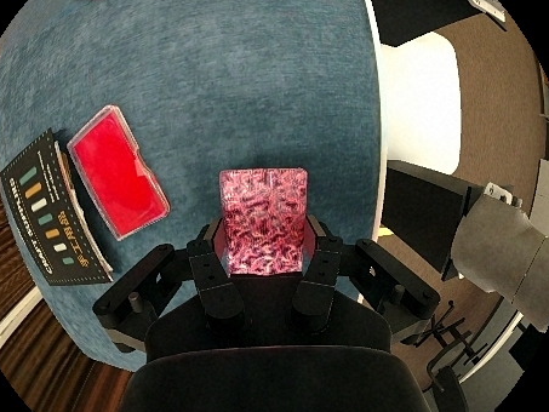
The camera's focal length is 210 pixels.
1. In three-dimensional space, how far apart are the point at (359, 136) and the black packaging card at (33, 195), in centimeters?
I get 38.5 centimeters.
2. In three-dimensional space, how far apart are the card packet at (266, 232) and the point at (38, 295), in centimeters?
I get 81.0 centimeters.
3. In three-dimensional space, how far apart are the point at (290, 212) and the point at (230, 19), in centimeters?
I get 18.4 centimeters.
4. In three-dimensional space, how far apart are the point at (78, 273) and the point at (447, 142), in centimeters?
I get 100.9 centimeters.
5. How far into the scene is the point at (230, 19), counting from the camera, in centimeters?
The camera is 14.3 centimeters from the point at (230, 19).
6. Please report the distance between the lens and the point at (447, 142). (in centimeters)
About 57.4 centimeters.
